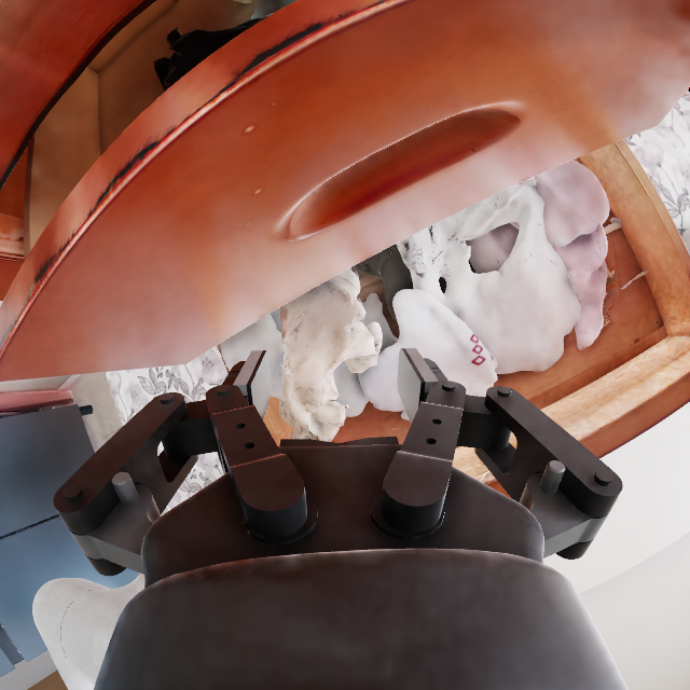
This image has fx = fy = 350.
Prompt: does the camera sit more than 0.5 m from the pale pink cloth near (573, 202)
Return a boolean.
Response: false

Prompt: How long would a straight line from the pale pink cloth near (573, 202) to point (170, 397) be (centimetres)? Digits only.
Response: 29.0

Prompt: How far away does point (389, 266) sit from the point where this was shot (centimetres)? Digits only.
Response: 26.5

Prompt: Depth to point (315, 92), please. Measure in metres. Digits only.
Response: 0.065

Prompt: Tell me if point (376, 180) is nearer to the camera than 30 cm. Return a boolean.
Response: true

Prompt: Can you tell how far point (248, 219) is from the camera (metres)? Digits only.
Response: 0.106

